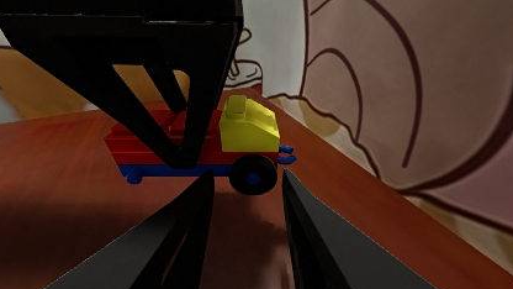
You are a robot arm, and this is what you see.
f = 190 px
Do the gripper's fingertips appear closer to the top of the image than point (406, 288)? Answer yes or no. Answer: yes
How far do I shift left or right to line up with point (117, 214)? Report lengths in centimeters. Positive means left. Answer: 13.9
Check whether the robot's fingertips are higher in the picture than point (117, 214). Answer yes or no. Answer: yes
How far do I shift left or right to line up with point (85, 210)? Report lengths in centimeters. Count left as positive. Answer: 17.6
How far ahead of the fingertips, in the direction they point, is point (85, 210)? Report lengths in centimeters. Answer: 4.4
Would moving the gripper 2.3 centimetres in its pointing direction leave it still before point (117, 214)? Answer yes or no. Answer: yes
